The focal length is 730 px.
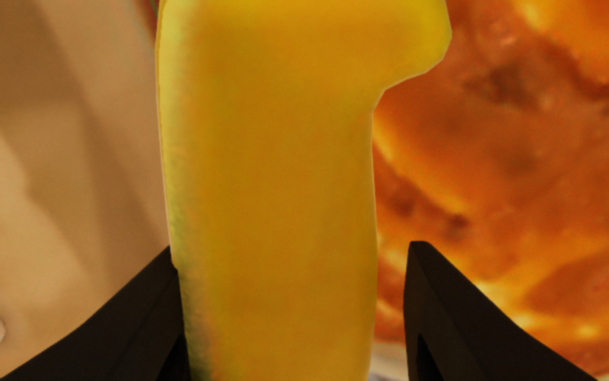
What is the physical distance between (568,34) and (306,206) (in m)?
0.17

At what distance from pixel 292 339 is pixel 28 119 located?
7.8 centimetres

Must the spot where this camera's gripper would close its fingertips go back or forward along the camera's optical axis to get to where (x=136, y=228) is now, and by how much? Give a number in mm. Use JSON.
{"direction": "forward", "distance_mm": 48}

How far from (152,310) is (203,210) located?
15 mm

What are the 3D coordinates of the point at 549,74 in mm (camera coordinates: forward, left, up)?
(239, -80, 38)

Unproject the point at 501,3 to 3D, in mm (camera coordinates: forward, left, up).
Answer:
(227, -61, 58)

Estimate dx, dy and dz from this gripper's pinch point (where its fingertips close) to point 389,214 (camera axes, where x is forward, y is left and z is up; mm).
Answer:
(154, -32, 4)

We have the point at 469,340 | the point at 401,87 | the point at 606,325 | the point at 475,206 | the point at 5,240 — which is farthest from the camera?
the point at 606,325

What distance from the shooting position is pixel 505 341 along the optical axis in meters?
0.08

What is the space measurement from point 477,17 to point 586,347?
157 mm

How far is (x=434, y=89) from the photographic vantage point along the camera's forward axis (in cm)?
24.3

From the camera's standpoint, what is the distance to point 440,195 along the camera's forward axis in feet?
0.87

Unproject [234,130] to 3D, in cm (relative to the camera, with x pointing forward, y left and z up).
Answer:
(8.8, 0.8, 0.7)

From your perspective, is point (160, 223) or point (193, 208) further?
point (160, 223)

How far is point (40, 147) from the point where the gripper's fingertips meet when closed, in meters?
0.07

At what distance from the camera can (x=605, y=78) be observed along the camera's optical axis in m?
0.24

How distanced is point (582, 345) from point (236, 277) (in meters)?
0.25

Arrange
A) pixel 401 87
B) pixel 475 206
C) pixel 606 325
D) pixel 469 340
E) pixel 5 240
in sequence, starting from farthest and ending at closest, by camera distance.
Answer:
pixel 606 325 → pixel 475 206 → pixel 401 87 → pixel 5 240 → pixel 469 340

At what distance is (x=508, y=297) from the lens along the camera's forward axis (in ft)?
0.96

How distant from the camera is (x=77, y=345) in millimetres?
78

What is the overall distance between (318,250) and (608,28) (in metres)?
0.17

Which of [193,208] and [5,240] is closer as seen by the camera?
[193,208]

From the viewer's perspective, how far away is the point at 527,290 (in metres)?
0.29

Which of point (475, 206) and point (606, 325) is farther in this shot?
point (606, 325)

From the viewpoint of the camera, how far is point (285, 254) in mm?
99

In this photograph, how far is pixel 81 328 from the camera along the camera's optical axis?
0.08 metres

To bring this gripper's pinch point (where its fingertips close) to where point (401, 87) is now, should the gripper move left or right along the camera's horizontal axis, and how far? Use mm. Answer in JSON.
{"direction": "right", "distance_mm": 33}
